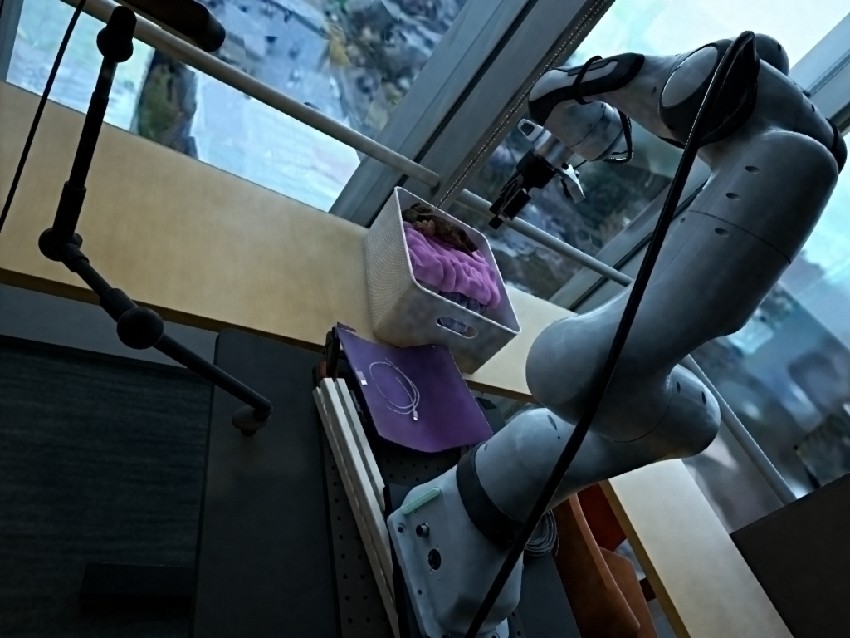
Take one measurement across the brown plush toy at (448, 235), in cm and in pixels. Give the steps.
Real size ~ 18.0 cm
Endpoints: (410, 208), (472, 252)
Size in pixels = sqrt((472 - 410)**2 + (252 - 208)**2) = 76 px
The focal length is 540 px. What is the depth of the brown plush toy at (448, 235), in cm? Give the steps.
Depth = focal length * real size / size in pixels = 540 * 18.0 / 76 = 127.9 cm
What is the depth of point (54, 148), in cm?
89.9
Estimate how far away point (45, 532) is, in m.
1.178
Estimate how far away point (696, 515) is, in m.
1.420
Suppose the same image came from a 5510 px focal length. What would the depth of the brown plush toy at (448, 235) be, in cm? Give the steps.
Depth = focal length * real size / size in pixels = 5510 * 18.0 / 76 = 1305.0 cm
